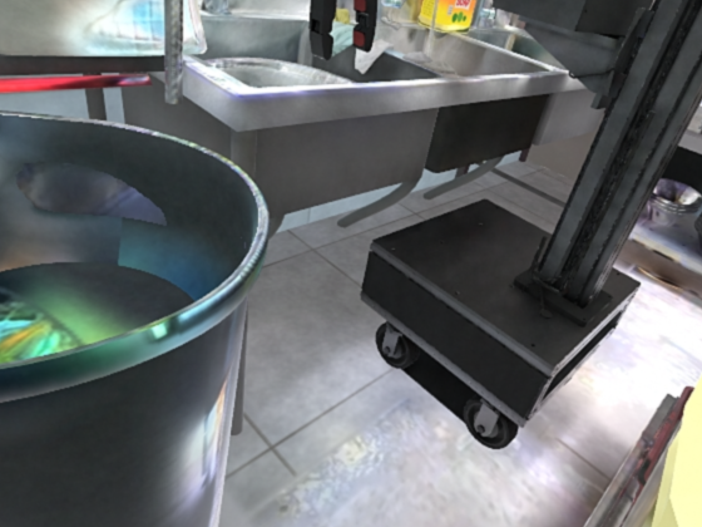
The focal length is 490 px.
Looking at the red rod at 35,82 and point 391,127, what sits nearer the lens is the red rod at 35,82.
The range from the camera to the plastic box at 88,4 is 686 millimetres.
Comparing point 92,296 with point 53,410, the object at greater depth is point 92,296.
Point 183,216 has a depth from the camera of 735 millimetres.
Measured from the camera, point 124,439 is 467 millimetres away.
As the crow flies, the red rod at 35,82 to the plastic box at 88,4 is 126 millimetres.
